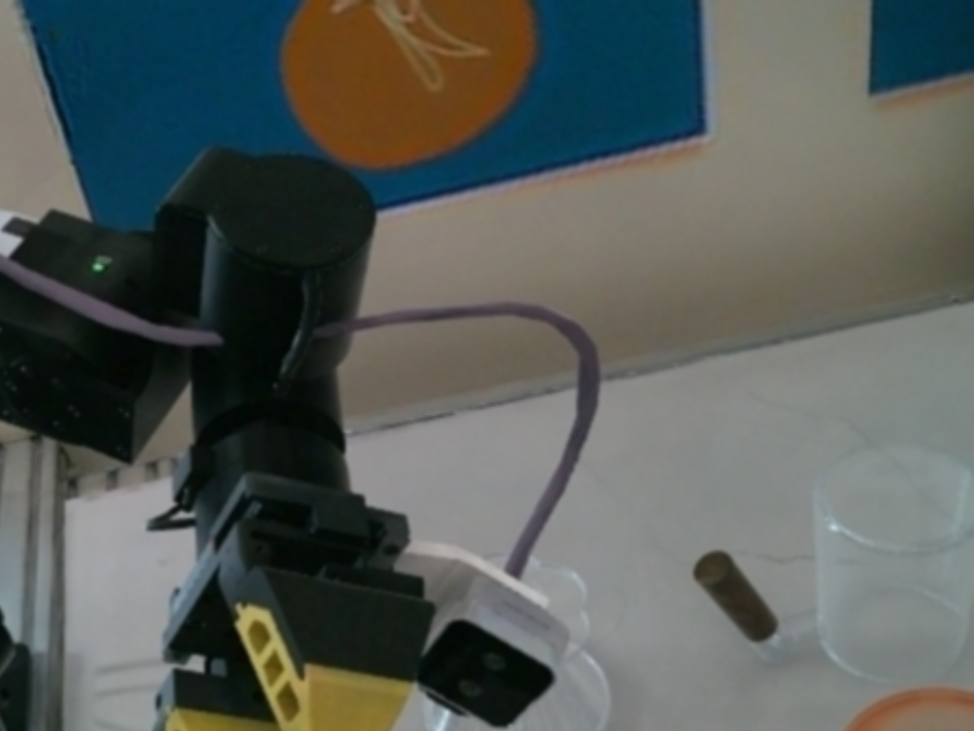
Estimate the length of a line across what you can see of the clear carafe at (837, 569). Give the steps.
Real span ≈ 11.7 cm
Opposite edges: (824, 646), (859, 446)
Apparent span = √((859 − 824)² + (646 − 446)²) = 203 px
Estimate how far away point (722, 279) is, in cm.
114.4
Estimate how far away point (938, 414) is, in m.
1.018
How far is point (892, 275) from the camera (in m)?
1.153
